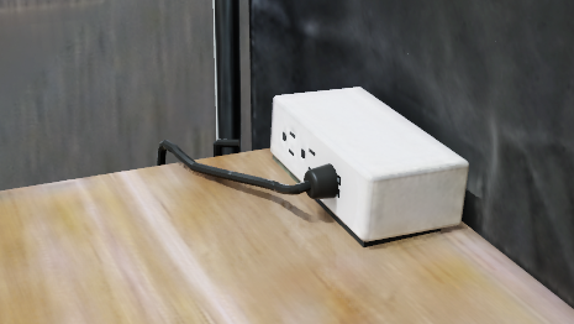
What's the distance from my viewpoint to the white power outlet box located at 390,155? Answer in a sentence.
Looking through the camera, the white power outlet box located at 390,155 is about 568 mm away.
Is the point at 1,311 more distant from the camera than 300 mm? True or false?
true
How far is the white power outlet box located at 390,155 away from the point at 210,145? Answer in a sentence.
Between the white power outlet box located at 390,155 and the point at 210,145, the distance is 1519 mm.
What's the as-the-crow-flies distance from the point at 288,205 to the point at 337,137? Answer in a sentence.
Between the point at 288,205 and the point at 337,137, the distance is 56 mm.
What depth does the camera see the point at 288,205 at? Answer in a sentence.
The camera depth at the point at 288,205 is 607 mm.
